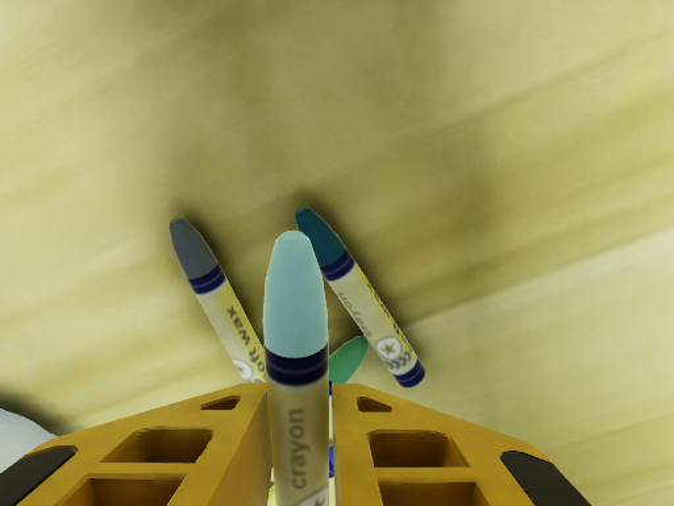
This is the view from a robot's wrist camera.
Would the dark teal crayon seen at [369, 322] be farther from the viewpoint than the light blue crayon seen at [298, 388]?
=> Yes.
Give the depth of the spot at [669, 295] relative to the camera. I need it in centimetres. Roughly is fine.
=> 16cm.
I'd like the distance from the camera to the spot at [311, 301]. I need it in centimetres. Roughly is fine.
=> 7cm.
